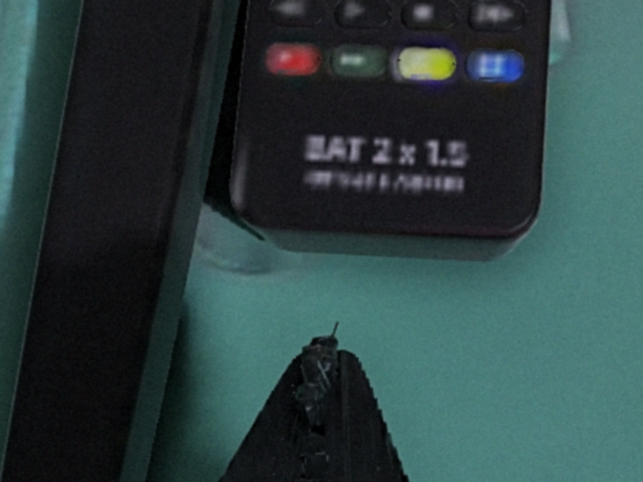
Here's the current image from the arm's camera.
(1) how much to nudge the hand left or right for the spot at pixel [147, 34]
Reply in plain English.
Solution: Estimate: 29 mm to the left.
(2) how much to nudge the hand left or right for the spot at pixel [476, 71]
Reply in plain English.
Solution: Estimate: 20 mm to the right.
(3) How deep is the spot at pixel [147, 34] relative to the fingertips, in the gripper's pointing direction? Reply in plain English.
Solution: Roughly 62 mm ahead of the tips.
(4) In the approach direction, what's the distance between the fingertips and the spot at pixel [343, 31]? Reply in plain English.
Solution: About 59 mm, forward only.
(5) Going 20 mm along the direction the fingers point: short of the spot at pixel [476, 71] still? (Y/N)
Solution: Y
